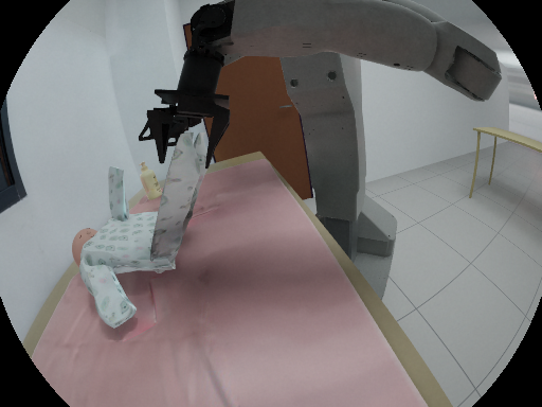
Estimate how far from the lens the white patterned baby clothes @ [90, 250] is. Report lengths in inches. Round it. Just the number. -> 10
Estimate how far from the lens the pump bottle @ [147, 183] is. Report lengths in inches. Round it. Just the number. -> 29
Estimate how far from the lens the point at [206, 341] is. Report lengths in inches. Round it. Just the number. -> 8
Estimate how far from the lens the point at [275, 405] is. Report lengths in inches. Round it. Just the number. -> 5
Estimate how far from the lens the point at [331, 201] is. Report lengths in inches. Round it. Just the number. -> 28
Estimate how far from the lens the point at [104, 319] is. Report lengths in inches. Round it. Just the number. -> 7
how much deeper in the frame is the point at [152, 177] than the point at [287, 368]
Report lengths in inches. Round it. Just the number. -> 24
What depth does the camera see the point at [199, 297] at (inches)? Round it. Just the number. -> 10
